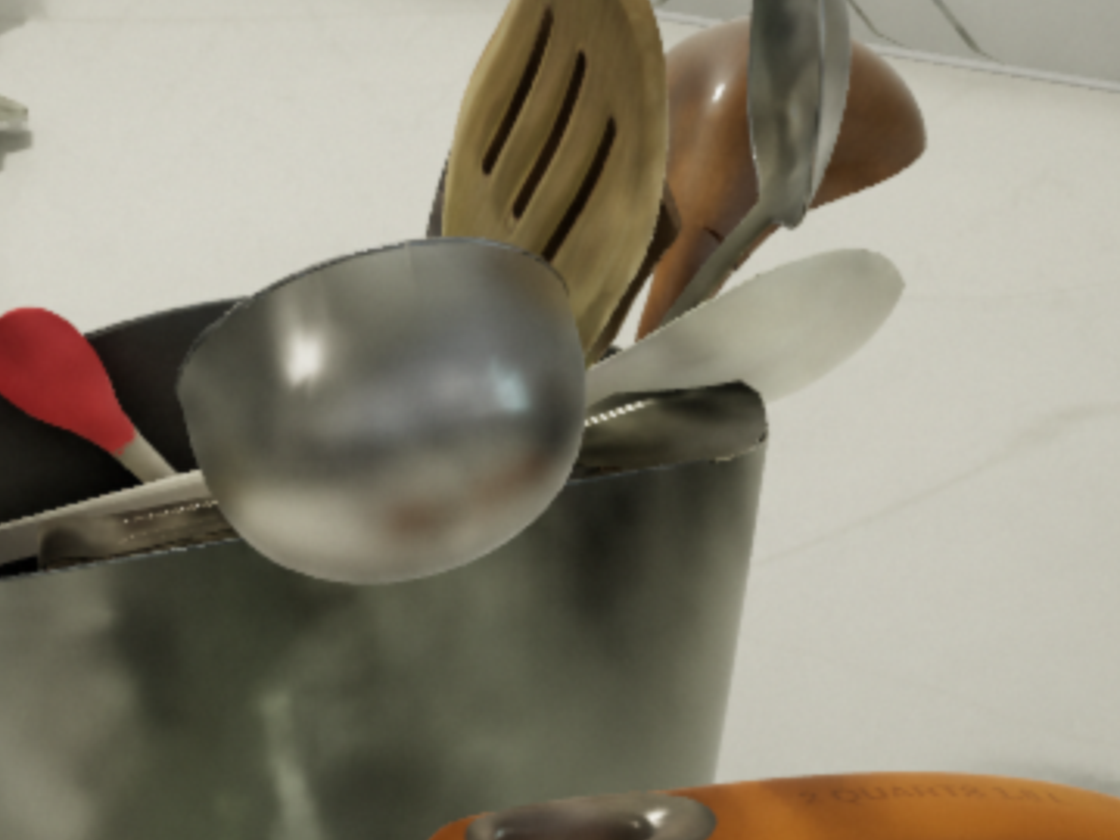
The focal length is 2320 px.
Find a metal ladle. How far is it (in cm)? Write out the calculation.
Location: (359, 384)
Edges: (199, 469), (584, 356)
Apparent size = √((584 - 199)² + (469 - 356)²) = 401 px
Actual size ≈ 6.4 cm
Distance = focal length · actual size / apparent size = 2320 · 6.4 / 401 = 37.0 cm
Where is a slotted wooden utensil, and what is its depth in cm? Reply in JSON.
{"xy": [564, 45], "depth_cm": 38.6}
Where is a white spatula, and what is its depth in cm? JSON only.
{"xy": [779, 325], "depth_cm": 48.4}
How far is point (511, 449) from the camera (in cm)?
35.8
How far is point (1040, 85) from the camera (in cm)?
126.0
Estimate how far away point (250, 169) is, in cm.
114.6
